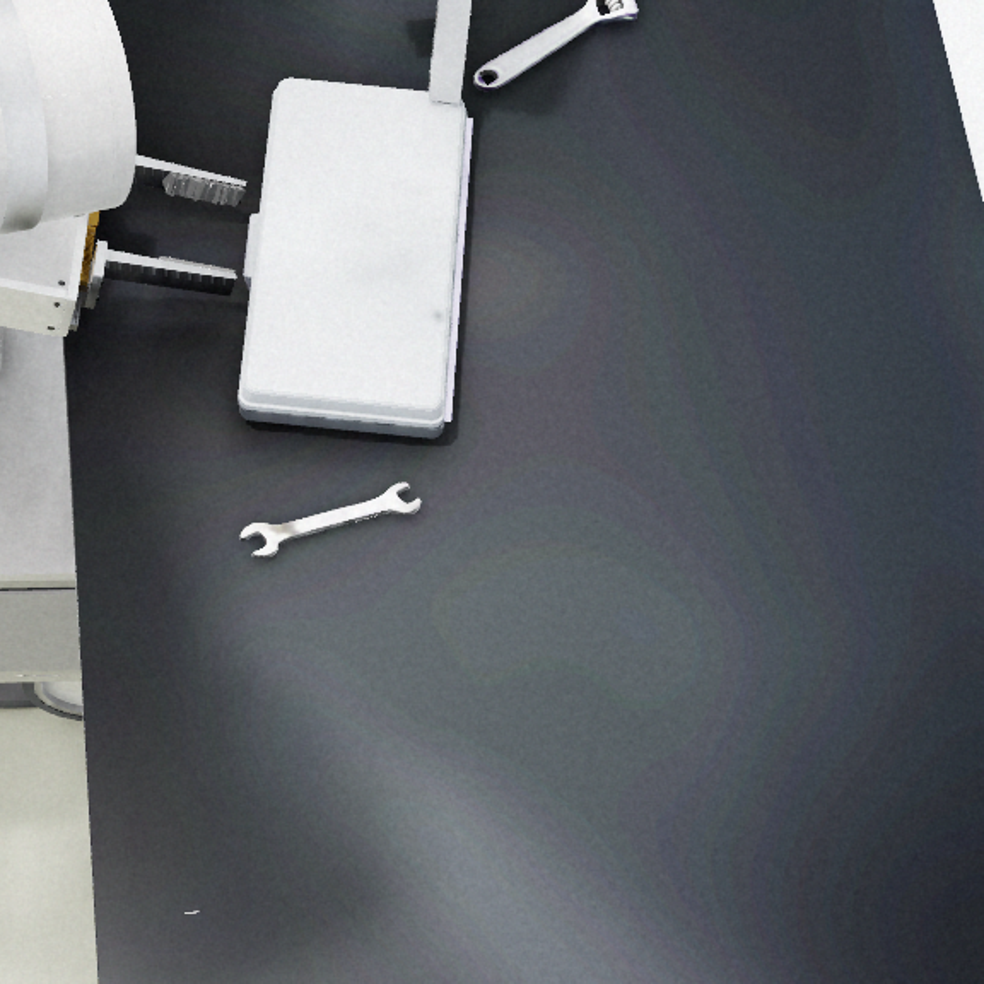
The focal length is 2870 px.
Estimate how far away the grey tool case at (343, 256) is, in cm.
179.9
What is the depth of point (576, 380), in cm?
178.7
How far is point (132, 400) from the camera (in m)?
1.763
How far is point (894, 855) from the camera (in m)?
1.639
